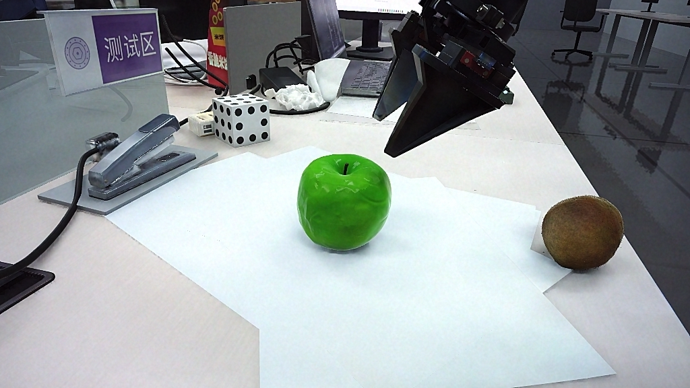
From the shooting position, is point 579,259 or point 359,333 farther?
point 579,259

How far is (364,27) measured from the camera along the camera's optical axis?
1.412 metres

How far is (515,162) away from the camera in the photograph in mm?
585

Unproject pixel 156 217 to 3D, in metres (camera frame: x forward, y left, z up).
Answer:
(0.415, 0.177, -0.023)

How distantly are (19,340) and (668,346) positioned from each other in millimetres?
411

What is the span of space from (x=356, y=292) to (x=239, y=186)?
0.218 m

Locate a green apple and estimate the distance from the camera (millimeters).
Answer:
(360,210), 337 millimeters

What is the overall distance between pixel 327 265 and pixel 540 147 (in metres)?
0.434

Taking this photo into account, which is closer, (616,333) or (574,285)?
(616,333)

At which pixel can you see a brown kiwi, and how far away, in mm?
(580, 238), 335 mm

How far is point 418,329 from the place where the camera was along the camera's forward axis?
0.290 meters

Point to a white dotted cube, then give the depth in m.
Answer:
[253,110], 0.597 m

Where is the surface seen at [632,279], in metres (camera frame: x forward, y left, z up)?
(0.352, -0.229, -0.068)

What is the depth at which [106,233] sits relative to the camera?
390mm

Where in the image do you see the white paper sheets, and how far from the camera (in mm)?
(537,333), 290 mm

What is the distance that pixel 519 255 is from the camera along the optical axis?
1.227 ft

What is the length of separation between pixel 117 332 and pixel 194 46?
1.425m

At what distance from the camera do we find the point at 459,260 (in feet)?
1.198

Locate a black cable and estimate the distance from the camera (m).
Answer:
(55, 235), 0.373 m

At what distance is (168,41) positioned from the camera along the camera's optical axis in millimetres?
905

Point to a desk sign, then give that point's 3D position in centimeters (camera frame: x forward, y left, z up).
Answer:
(137, 54), at (58.0, 27.3, 18.3)

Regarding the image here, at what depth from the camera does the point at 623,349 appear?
282 millimetres
